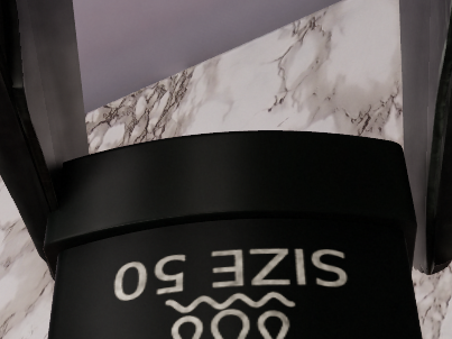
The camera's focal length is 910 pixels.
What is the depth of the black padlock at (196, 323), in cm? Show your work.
Real span ≈ 5.2 cm
Opposite edges: (49, 323), (419, 323)
Span in the image = 419 − 49 = 370 px
Depth = focal length × real span / span in the image = 910 × 5.2 / 370 = 12.8 cm
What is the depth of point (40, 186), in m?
0.138
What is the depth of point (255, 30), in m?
0.763
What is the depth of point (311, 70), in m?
0.649
